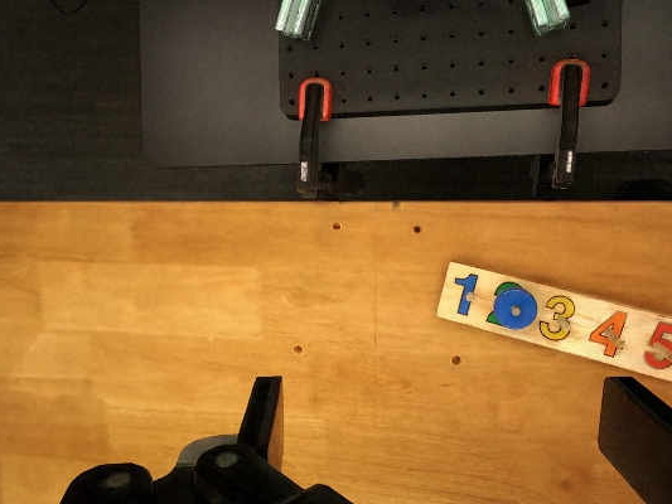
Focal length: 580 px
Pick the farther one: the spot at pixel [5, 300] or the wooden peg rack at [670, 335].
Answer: spot at pixel [5, 300]
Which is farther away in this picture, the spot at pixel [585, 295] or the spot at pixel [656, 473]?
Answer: spot at pixel [585, 295]
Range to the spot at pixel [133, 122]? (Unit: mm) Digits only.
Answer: 1481
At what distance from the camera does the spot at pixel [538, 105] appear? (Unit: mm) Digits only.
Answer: 512
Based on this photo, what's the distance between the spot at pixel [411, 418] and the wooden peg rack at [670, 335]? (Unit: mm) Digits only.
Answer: 244
